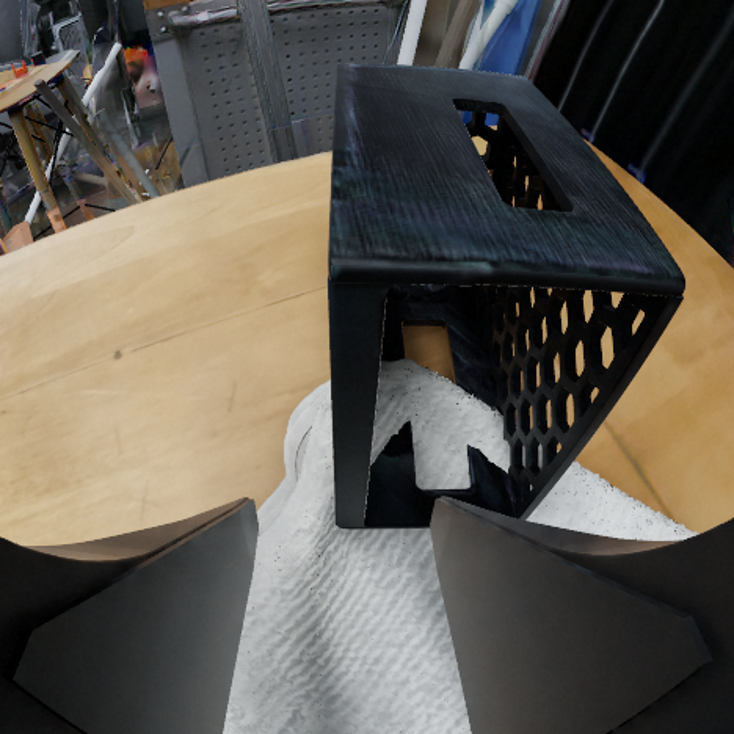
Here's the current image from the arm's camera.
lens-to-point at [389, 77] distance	15.9 cm.
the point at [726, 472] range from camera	22.2 cm.
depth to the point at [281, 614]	16.3 cm.
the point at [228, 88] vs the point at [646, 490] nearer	The point at [646, 490].
